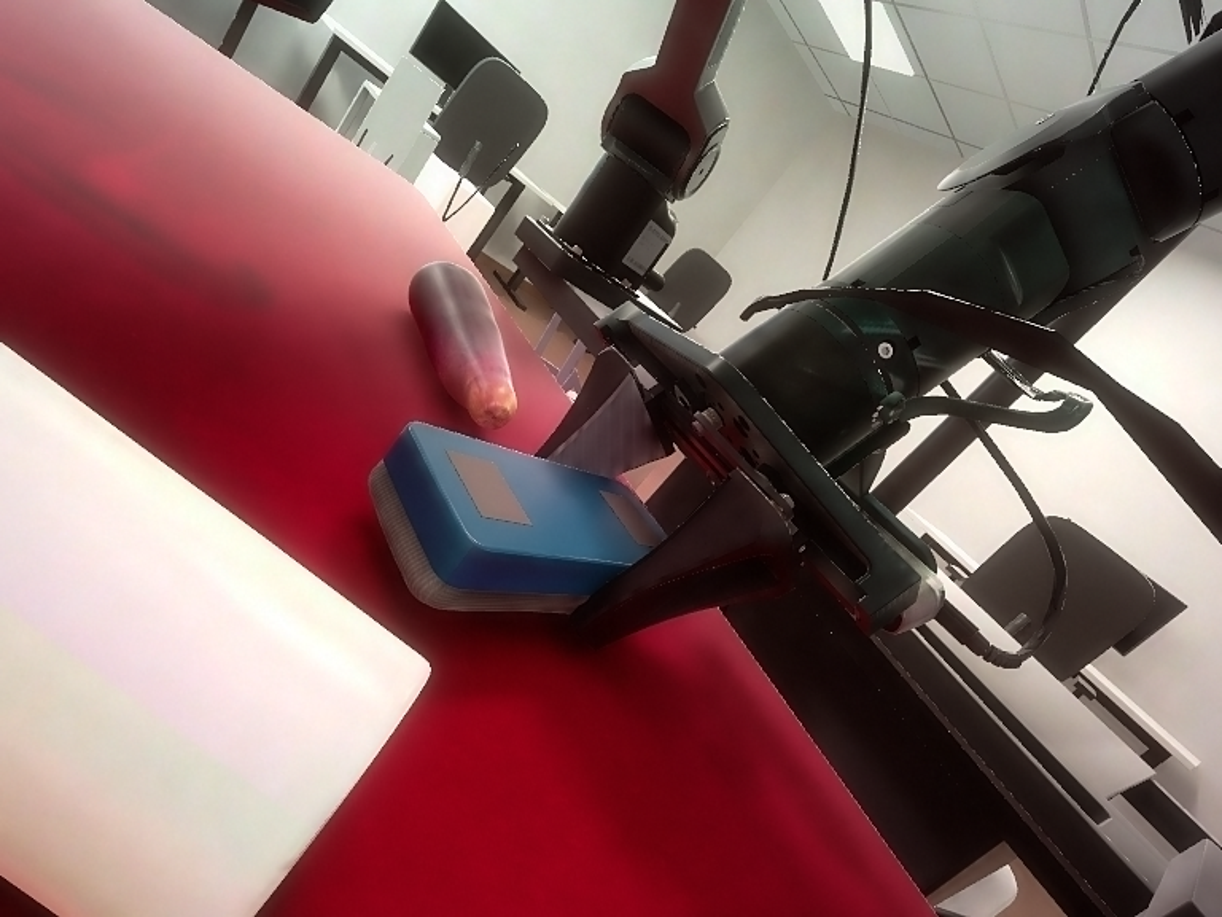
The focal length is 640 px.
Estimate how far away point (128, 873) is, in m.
0.071
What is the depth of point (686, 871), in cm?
17.2
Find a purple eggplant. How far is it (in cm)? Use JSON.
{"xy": [463, 320], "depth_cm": 32.1}
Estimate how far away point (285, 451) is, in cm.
19.9
